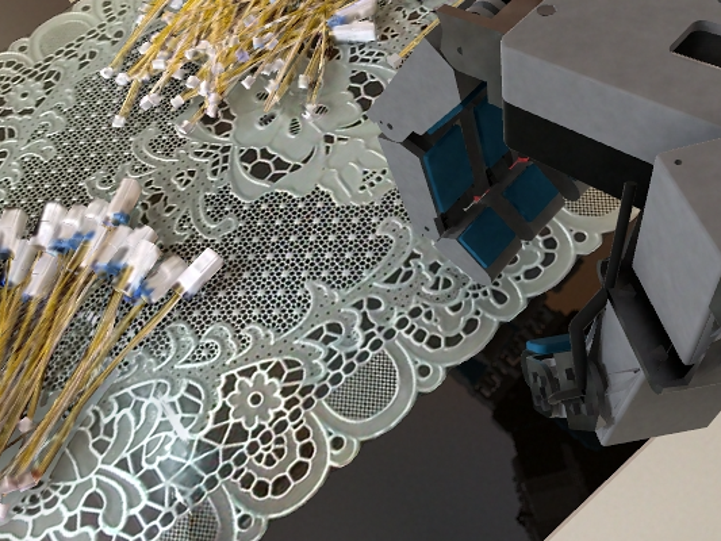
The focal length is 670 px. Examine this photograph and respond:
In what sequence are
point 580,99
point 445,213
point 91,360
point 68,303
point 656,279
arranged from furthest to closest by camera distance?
point 68,303, point 91,360, point 445,213, point 580,99, point 656,279

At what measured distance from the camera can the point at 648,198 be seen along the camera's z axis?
14.6 centimetres

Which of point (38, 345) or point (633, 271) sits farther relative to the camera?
point (38, 345)

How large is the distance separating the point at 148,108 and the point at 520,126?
0.314 m

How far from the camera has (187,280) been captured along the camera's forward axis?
14.62 inches

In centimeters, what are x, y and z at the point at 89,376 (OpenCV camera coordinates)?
(-14.0, 5.5, 35.2)

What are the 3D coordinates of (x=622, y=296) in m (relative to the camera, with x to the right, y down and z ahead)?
(0.066, 0.007, 0.167)

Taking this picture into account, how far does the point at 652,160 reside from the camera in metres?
0.170

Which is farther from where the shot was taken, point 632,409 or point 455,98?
point 455,98

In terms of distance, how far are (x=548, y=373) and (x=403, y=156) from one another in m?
0.103

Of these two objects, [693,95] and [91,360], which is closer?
[693,95]

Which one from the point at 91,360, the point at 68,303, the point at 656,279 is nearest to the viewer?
the point at 656,279

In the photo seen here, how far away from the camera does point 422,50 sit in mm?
216

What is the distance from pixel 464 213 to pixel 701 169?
0.560 feet

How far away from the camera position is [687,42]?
7.24 inches

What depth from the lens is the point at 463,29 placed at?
0.196m

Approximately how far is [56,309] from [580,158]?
0.970 ft

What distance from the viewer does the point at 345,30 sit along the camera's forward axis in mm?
445

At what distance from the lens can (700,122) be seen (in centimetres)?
15.2

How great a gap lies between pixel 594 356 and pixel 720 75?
0.077 m

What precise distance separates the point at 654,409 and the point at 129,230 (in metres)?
0.301

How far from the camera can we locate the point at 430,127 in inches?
9.70

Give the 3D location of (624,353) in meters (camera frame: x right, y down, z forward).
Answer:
(0.066, 0.021, 0.167)
